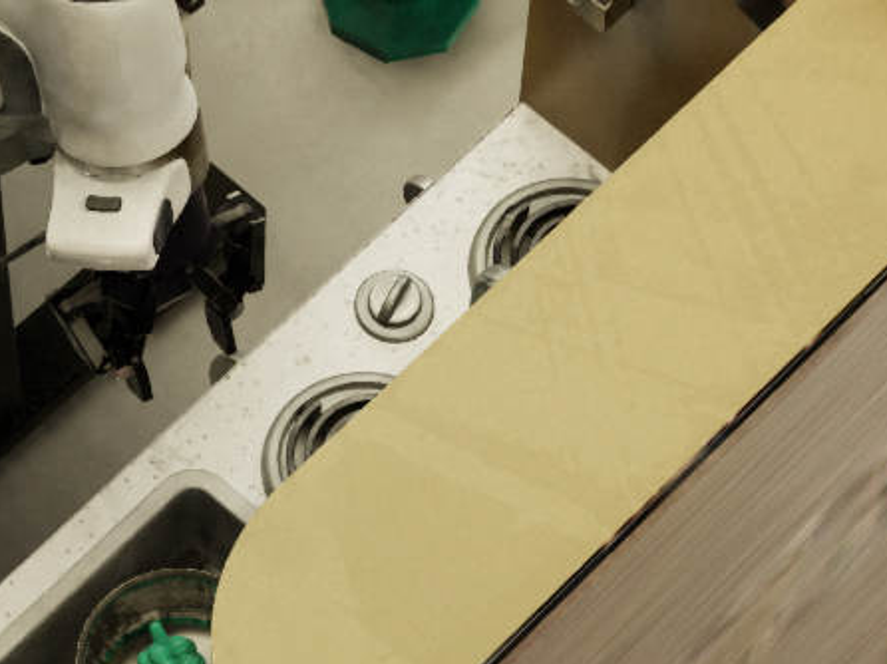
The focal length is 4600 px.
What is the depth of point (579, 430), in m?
2.553
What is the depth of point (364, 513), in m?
2.522
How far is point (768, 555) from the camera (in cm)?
280.3
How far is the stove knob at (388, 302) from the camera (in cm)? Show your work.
True size ≈ 3.6 cm
Opposite edges: (367, 302), (421, 302)
Size in the image = 421 - 367 = 54 px
Distance = focal length * true size / size in the image = 4600 * 3.6 / 54 = 306.7 cm
